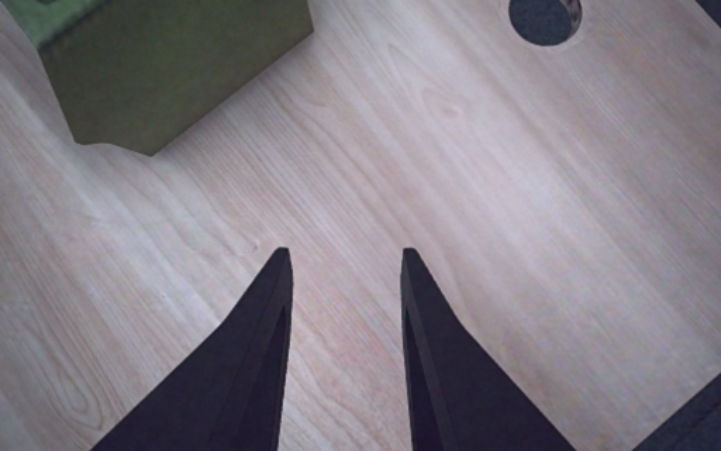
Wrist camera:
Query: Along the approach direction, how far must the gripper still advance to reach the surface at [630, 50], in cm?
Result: It's 22.0 cm.
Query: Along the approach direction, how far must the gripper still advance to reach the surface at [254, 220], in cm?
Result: It's 12.9 cm.
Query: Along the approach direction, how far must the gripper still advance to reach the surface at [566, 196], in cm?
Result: It's 14.2 cm.
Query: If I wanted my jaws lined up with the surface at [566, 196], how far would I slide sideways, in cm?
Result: It comes to 13.9 cm to the right.
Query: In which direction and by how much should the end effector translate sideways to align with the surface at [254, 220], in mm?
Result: Around 66 mm to the left.
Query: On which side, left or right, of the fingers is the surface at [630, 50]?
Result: Going by the photo, right.
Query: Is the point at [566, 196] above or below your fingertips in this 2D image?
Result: In the 2D image, the point at [566, 196] is above the fingertips.
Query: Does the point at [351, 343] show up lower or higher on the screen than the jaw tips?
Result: In the photo, the point at [351, 343] appears lower than the jaw tips.
